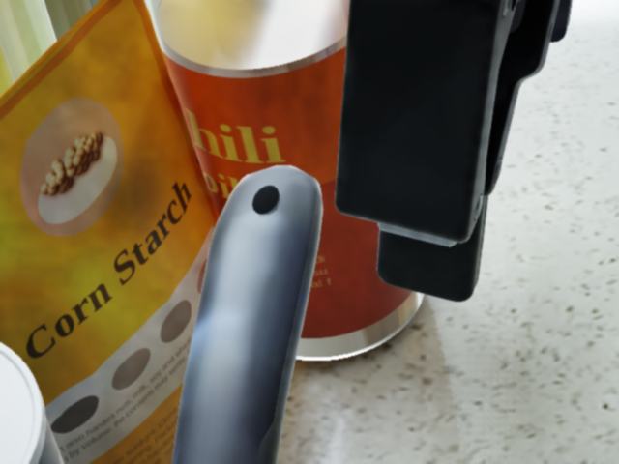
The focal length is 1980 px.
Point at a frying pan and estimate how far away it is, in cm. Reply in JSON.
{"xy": [258, 231], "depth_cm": 51.1}
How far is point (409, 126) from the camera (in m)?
0.366
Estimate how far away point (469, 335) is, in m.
0.692
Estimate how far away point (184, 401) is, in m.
0.486
